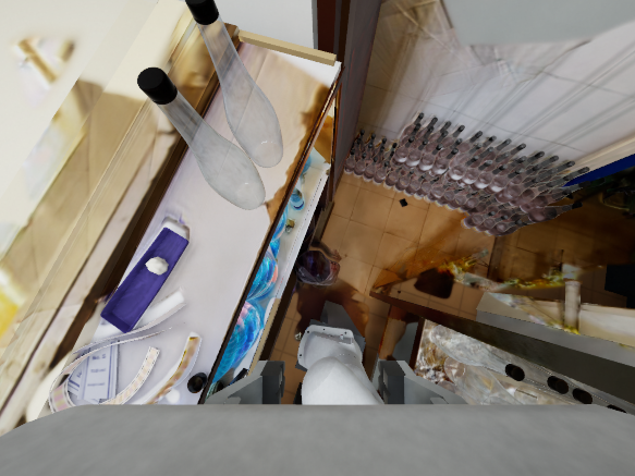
Operator: How far off is the printed label sheets at <96, 370> from whoever took this picture? Use centimetres. Round it. Number only.
Robot: 44
Operator: Distance to the bottle at <260, 141> exceeds distance to pixel <317, 451> by how much? Use centimetres. Round it. Number only.
Robot: 35
Operator: Find the depth of the purple tray at <143, 285>. Use centimetres. Round it. Number only.
Robot: 47
